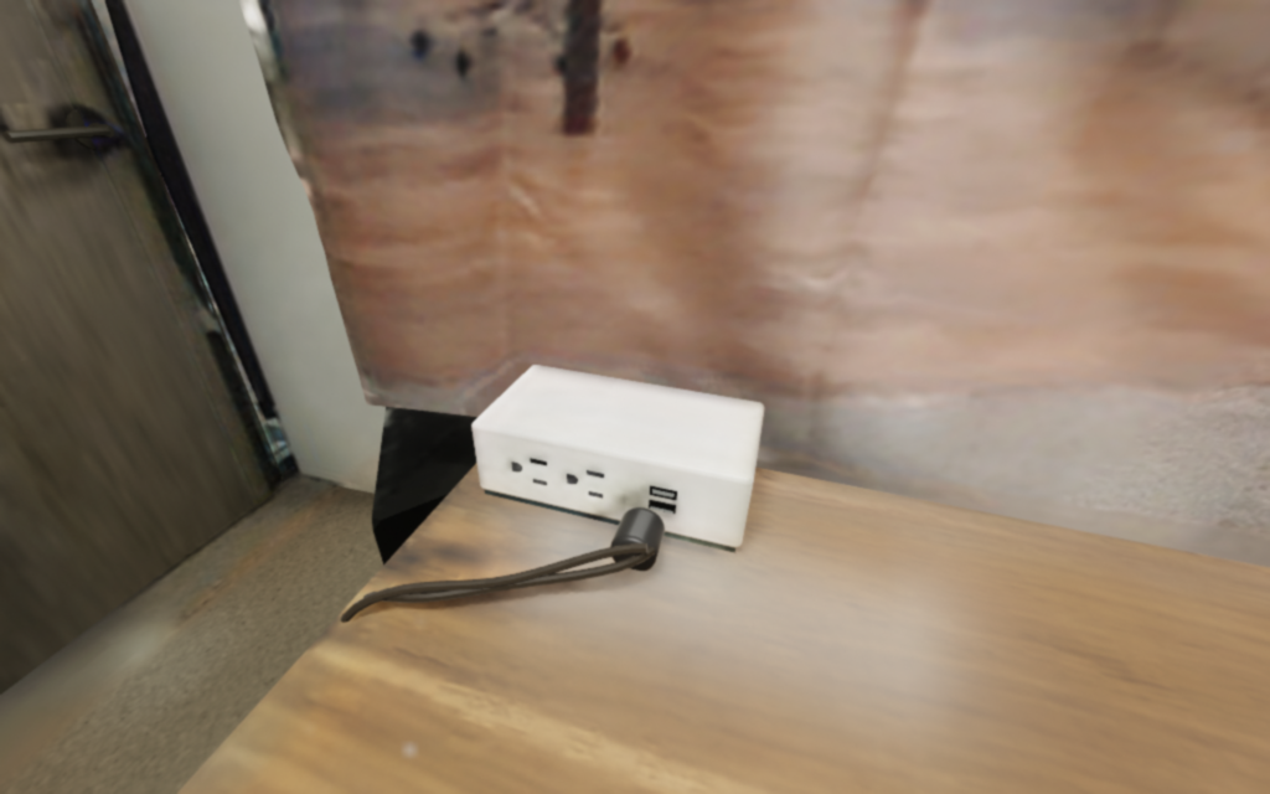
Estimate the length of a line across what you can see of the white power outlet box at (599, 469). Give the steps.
Physical size ≈ 13.8 cm
Edges: (475, 448), (751, 495)
Apparent size = sqrt((751 - 475)^2 + (495 - 448)^2) = 280 px
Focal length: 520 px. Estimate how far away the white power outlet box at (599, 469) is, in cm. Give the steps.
Depth = focal length * physical size / apparent size = 520 * 13.8 / 280 = 25.6 cm
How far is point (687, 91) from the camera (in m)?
0.272
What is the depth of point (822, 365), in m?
0.308
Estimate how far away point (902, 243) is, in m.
0.274
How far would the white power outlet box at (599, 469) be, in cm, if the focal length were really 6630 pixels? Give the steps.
Depth = focal length * physical size / apparent size = 6630 * 13.8 / 280 = 326.8 cm
